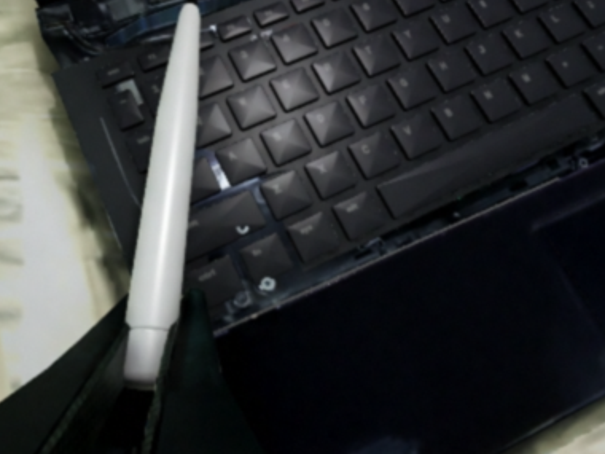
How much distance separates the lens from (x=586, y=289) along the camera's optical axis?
0.608ft

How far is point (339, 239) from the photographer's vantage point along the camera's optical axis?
0.170 meters

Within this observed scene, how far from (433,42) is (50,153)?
6.98 inches

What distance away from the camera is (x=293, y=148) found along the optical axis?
0.171 m

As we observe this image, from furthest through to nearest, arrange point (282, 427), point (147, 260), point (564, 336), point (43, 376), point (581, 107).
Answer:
point (581, 107)
point (564, 336)
point (282, 427)
point (147, 260)
point (43, 376)

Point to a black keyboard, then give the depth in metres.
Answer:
[487,34], 0.205 metres

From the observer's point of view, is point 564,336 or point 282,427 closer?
point 282,427

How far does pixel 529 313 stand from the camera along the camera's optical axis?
0.178 meters

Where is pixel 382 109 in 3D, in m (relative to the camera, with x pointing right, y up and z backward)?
(0.031, 0.050, -0.183)

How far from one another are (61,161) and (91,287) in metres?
0.058

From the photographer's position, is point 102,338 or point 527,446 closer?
point 102,338

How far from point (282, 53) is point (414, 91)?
5.9 centimetres

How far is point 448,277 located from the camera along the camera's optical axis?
6.85 inches

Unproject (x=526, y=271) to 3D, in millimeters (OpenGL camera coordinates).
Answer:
(83, -16, -182)

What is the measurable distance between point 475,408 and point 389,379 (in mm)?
32

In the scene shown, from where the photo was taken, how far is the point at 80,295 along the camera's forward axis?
161mm

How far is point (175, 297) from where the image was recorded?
8.1 centimetres

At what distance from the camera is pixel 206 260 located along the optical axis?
157mm
